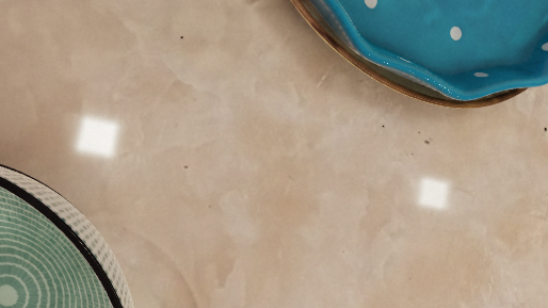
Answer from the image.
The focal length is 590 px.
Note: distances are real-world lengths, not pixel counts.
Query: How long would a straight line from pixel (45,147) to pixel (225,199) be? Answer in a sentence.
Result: The direct distance between pixel (45,147) and pixel (225,199) works out to 3.1 in.
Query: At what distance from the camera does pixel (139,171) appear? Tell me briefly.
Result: In camera coordinates, pixel (139,171) has a depth of 9.9 in.
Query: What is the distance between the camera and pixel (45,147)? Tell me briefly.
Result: Pixel (45,147) has a depth from the camera of 9.3 in.
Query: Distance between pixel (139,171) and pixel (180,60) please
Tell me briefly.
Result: The distance from pixel (139,171) to pixel (180,60) is 2.1 in.
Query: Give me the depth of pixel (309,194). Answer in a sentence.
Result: From where the picture was taken, pixel (309,194) is about 11.0 in away.
